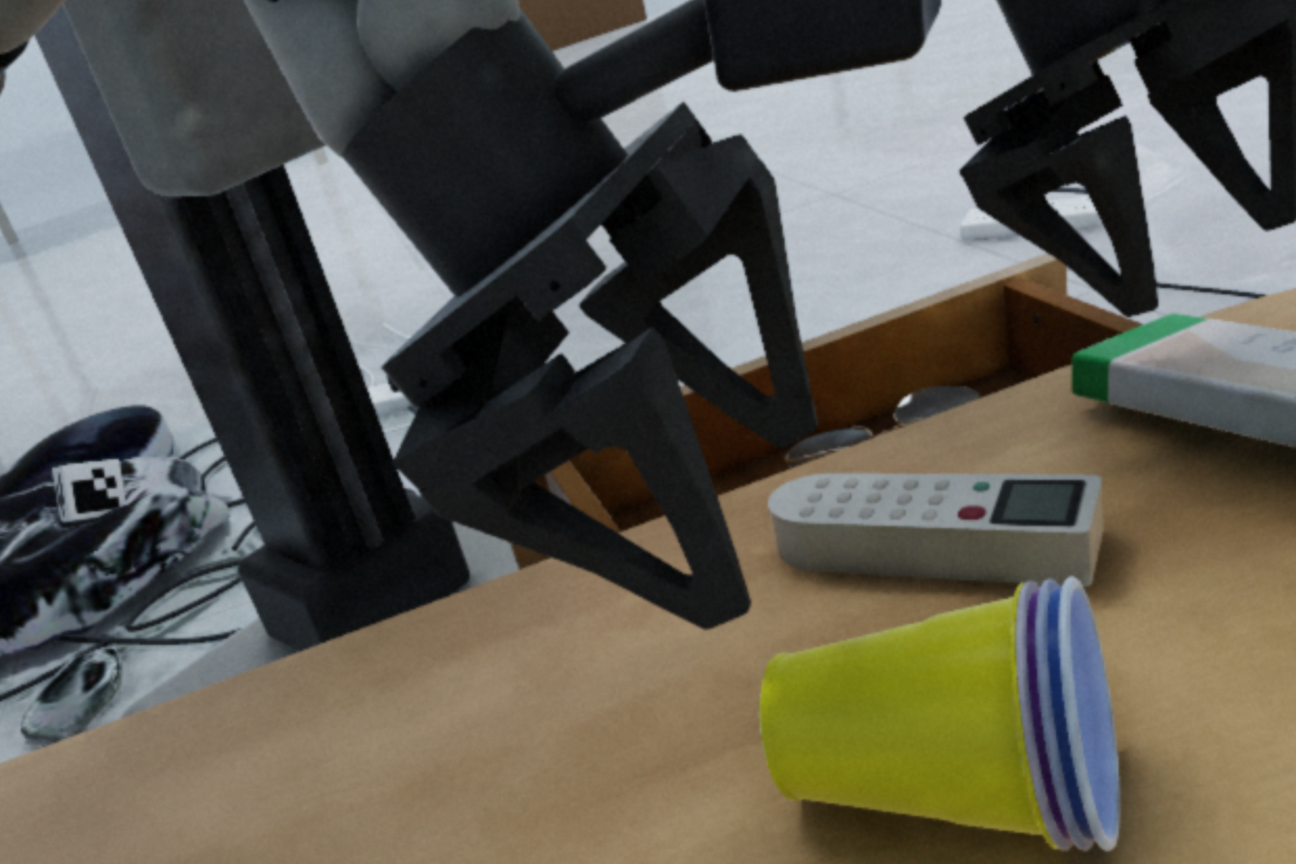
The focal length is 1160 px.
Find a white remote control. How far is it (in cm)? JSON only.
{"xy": [977, 545], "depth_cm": 43.0}
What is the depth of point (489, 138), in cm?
26.6
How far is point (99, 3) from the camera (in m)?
0.66
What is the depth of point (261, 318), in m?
0.88
